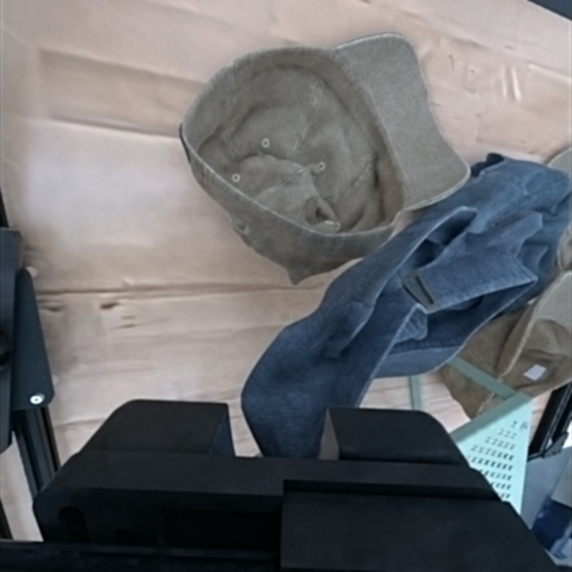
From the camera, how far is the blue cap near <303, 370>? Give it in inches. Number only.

3.8

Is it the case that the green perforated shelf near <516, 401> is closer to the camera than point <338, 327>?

No

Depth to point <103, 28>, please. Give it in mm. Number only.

196

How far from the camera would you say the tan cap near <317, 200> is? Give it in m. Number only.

0.232

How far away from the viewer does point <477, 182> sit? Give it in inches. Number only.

11.2

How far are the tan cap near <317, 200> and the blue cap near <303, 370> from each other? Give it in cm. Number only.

17.4

